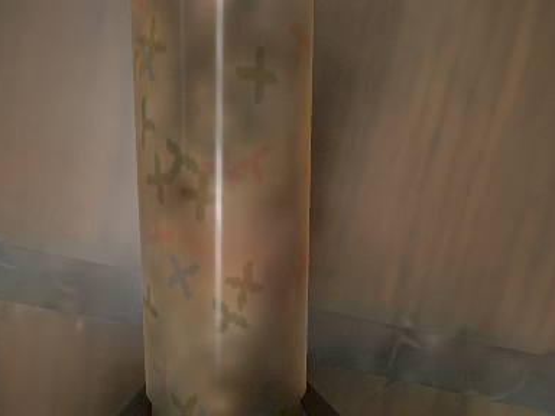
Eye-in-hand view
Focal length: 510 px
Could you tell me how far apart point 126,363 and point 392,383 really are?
7.1 centimetres
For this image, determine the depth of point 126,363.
13.0 centimetres
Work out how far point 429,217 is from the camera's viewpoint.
13.1 centimetres
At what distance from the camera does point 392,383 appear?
13.8 centimetres
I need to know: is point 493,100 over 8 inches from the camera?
no
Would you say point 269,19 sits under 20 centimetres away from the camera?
yes
